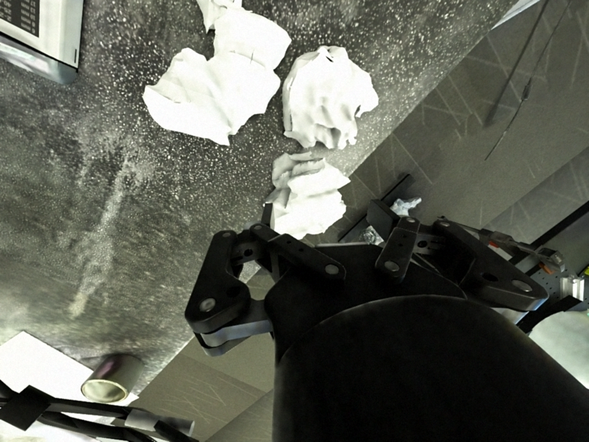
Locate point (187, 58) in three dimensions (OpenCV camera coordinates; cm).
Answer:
(-10.9, -16.6, 18.4)

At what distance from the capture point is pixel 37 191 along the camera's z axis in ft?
0.885

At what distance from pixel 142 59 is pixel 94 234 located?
10.86 inches

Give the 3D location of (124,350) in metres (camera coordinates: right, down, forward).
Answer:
(-0.372, 0.283, 0.393)

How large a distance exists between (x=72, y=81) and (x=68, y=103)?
0.029m

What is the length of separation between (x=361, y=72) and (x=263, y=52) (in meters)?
0.114

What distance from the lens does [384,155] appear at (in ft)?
3.648

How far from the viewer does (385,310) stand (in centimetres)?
4.0

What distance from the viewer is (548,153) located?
1158 millimetres

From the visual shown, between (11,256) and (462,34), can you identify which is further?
(11,256)

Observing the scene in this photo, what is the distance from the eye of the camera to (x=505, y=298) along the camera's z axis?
7.2cm

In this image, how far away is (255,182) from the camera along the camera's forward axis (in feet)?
0.930

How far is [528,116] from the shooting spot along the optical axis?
107.5 cm

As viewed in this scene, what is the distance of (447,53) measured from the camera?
239 millimetres

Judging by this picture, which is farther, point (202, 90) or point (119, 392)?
point (119, 392)

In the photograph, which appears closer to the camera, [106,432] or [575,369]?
[106,432]

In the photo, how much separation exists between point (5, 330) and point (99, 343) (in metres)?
0.165
